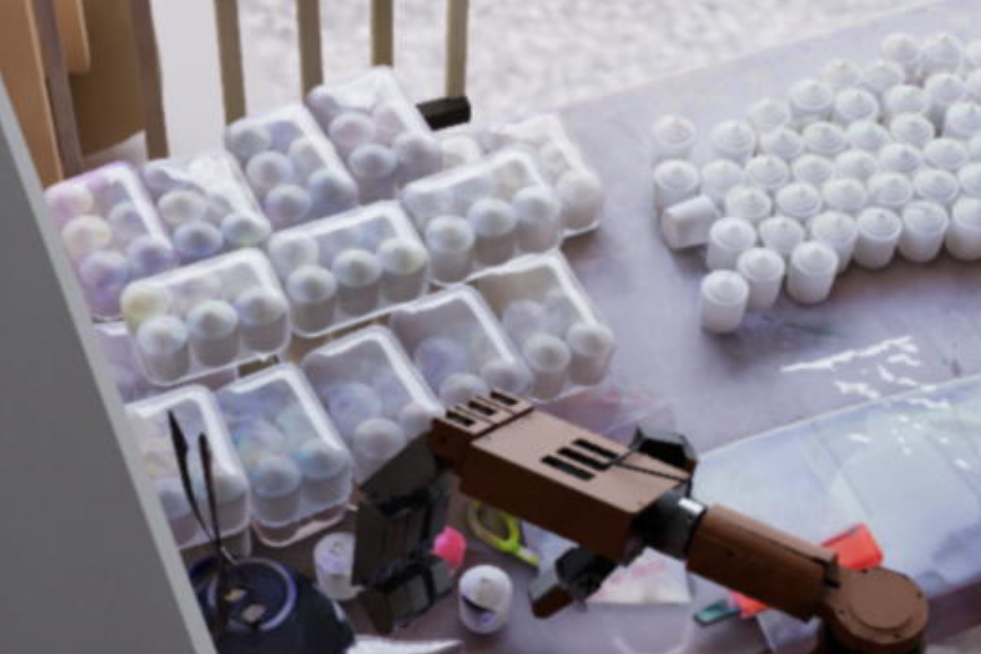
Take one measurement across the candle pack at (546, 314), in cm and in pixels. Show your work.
Real size: about 11.3 cm
Edges: (521, 262), (584, 391)
Size in pixels = sqrt((584 - 521)^2 + (391 - 262)^2) = 144 px
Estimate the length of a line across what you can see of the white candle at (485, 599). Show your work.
Real size: about 5.1 cm
Edges: (485, 565), (485, 632)
Size in pixels = 632 - 565 = 67 px
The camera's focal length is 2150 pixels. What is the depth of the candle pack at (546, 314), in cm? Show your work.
Distance = focal length * real size / size in pixels = 2150 * 11.3 / 144 = 168.7 cm
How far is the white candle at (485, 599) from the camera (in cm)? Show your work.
Distance = focal length * real size / size in pixels = 2150 * 5.1 / 67 = 163.7 cm
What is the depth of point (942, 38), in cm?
190.8
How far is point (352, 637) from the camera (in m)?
1.558
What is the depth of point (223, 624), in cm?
150.9
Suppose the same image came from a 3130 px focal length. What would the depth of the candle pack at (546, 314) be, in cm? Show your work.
Distance = focal length * real size / size in pixels = 3130 * 11.3 / 144 = 245.6 cm
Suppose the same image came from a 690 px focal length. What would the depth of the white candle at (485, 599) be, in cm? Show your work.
Distance = focal length * real size / size in pixels = 690 * 5.1 / 67 = 52.5 cm
